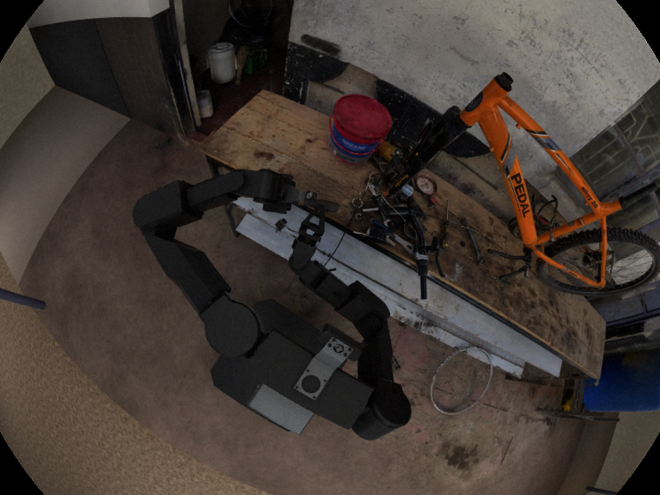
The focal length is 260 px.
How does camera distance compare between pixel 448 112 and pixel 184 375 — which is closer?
pixel 448 112

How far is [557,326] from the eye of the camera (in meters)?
0.95

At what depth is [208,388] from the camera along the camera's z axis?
1377 mm

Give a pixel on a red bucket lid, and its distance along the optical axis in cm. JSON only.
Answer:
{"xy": [362, 118], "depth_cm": 79.5}

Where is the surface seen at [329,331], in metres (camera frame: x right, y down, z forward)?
(-0.001, 0.161, 0.482)

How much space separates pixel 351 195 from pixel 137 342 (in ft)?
5.48

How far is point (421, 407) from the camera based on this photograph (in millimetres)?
1593

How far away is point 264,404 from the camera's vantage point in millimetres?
548

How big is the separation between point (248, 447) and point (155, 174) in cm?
216.3

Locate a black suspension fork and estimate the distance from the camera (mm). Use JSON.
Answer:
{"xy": [443, 133], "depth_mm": 506}

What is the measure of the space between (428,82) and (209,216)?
1.61 m

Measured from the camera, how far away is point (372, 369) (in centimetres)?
61.4

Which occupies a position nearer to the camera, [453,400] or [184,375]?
[184,375]

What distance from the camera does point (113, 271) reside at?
57.09 inches

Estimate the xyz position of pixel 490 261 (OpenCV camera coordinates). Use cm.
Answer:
(68.3, 6.0, 96.6)

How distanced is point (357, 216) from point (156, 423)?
182.8cm

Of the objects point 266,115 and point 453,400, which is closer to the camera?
point 266,115

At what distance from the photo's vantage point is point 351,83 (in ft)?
3.11

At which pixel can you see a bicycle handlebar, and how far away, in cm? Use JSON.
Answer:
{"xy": [422, 265], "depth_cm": 84.8}

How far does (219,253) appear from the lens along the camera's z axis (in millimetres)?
1678
